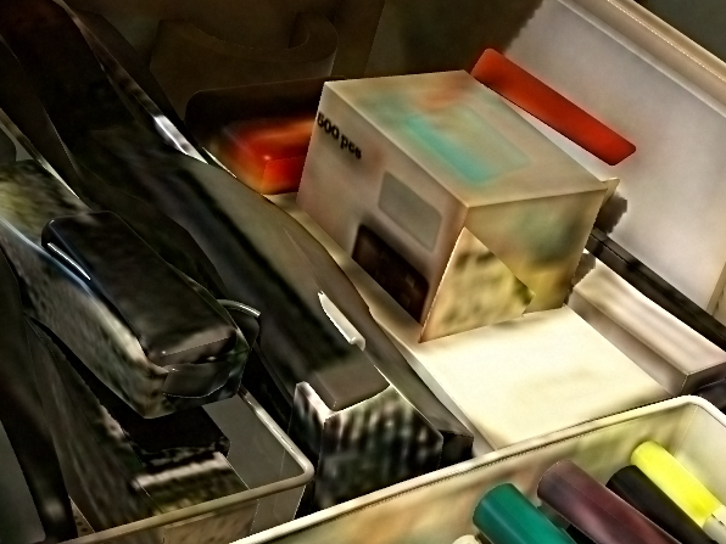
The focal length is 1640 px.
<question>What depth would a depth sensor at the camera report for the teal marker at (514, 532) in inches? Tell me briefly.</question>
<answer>The z-distance from the camera to the teal marker at (514, 532) is 19.3 inches.</answer>
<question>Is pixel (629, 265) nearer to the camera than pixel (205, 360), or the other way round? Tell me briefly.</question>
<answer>Of pixel (205, 360) and pixel (629, 265), the shallower in depth is pixel (205, 360).</answer>
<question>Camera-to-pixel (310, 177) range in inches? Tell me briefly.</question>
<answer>Looking through the camera, pixel (310, 177) is about 24.3 inches away.</answer>
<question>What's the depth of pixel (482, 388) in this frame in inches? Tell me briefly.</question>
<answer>The depth of pixel (482, 388) is 21.8 inches.</answer>
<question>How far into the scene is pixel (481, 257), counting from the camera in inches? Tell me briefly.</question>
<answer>From where the picture was taken, pixel (481, 257) is about 22.4 inches away.</answer>
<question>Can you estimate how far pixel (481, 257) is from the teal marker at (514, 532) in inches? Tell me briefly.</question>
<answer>distance from the teal marker at (514, 532) to pixel (481, 257) is roughly 4.5 inches</answer>
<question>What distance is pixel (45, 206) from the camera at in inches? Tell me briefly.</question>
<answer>In camera coordinates, pixel (45, 206) has a depth of 22.1 inches.</answer>
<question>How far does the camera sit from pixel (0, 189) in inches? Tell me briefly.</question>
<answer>Measured from the camera, pixel (0, 189) is 22.3 inches away.</answer>
